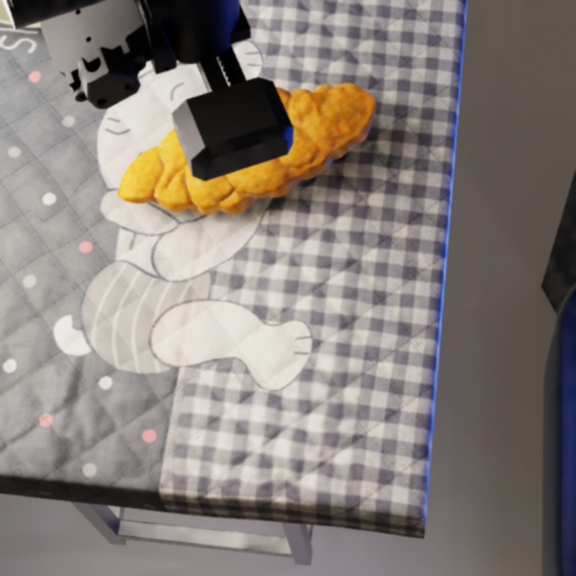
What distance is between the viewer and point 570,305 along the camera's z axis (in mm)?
1429

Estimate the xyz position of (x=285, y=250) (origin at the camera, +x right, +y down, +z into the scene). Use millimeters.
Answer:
(-2, -26, 897)

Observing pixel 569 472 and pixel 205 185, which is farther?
pixel 569 472

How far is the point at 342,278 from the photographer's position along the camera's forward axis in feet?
2.90

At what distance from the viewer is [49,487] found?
85.5 cm

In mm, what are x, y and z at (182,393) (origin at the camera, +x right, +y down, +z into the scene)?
(-71, 71, 858)

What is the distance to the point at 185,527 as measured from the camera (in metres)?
1.52

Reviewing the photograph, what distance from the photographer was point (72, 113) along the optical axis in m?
0.95

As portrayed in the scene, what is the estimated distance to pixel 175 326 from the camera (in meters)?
0.88

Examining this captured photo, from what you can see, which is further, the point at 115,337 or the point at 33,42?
the point at 33,42

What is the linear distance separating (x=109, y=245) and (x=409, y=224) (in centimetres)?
21.2

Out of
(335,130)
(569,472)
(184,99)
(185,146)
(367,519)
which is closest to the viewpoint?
(185,146)

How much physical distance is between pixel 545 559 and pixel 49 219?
77.4 centimetres

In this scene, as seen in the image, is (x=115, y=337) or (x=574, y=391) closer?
(x=115, y=337)

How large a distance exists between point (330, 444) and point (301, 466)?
0.079 feet

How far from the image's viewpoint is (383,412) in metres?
0.84

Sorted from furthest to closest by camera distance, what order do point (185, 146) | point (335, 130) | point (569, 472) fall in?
point (569, 472)
point (335, 130)
point (185, 146)

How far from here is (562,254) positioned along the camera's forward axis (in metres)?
1.53

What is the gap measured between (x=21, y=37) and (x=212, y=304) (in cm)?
27.1

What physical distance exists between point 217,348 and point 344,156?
0.559 feet

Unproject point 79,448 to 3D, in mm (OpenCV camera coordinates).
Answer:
(-138, 106, 848)

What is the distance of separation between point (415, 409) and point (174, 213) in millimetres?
222

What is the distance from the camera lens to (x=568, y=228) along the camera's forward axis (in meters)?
1.48
